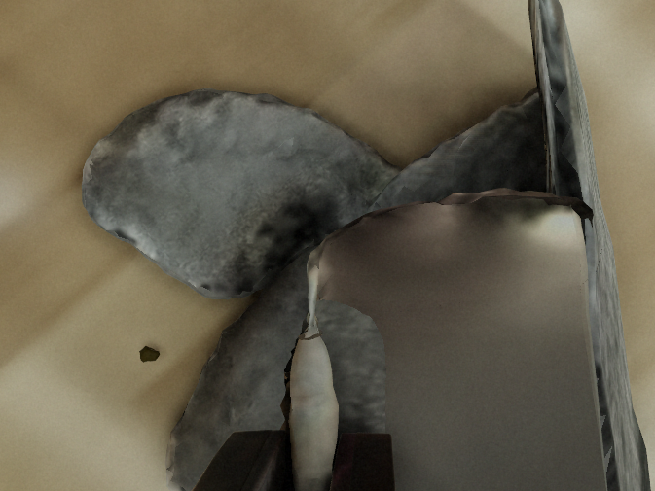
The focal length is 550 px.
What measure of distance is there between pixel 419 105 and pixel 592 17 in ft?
0.154

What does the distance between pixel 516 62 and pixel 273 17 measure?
60 mm

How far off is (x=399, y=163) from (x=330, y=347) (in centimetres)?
6.8

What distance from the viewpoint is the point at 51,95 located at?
0.452 ft

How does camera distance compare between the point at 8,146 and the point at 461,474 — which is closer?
the point at 461,474

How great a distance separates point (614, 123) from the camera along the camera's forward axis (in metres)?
0.128

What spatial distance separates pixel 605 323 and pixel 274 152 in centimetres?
8.0

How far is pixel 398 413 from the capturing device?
7.8 centimetres

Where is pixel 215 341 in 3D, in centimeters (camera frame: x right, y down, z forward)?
(-2.7, 2.3, 14.2)

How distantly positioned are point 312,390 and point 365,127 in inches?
3.22

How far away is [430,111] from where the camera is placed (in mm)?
131

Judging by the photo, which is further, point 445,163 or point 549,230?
point 445,163

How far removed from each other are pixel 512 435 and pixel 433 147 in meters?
0.074

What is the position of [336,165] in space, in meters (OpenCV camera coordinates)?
(0.002, -0.019, 0.130)

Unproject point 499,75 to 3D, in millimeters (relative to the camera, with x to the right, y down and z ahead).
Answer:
(42, -42, 128)

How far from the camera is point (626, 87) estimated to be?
126mm

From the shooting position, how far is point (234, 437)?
2.79 inches

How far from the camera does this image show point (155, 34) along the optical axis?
0.440ft

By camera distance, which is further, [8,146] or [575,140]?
[8,146]

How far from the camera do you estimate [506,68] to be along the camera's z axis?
0.420 feet

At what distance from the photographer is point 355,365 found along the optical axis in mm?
77
